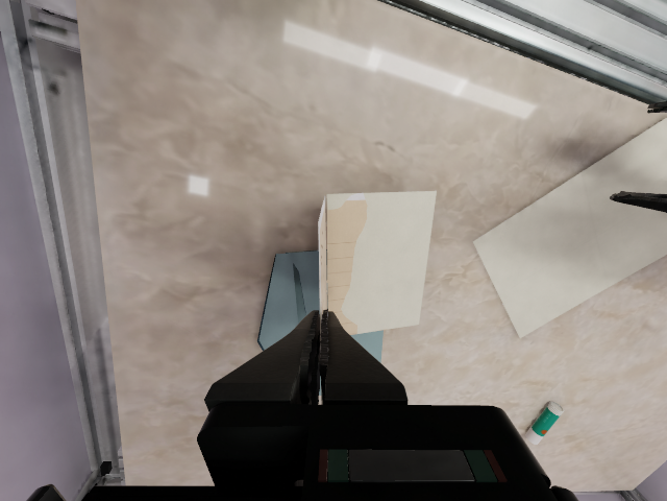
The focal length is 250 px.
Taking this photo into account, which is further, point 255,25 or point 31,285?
point 31,285

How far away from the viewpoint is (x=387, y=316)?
0.781ft

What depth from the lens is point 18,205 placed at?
25.1 cm

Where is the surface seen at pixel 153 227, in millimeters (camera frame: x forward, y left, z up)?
(239, 171, 22)

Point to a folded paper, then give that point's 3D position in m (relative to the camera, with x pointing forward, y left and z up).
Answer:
[385,228], at (0.208, -0.043, 0.018)

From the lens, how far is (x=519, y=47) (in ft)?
0.732

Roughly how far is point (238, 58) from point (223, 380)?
0.757ft

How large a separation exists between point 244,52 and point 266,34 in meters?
0.021

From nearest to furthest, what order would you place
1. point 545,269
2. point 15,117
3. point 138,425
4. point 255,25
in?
point 255,25 → point 15,117 → point 545,269 → point 138,425

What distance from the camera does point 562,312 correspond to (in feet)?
1.135

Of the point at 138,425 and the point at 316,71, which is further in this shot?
the point at 138,425

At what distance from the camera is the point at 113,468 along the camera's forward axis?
443 millimetres

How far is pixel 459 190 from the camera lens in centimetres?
26.1

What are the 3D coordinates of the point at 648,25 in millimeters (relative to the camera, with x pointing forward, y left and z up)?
(229, -287, 204)

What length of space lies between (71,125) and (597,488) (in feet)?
3.809

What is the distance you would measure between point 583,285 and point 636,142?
0.569 feet

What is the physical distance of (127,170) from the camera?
0.714 ft

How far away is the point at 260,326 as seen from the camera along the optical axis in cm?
29.7
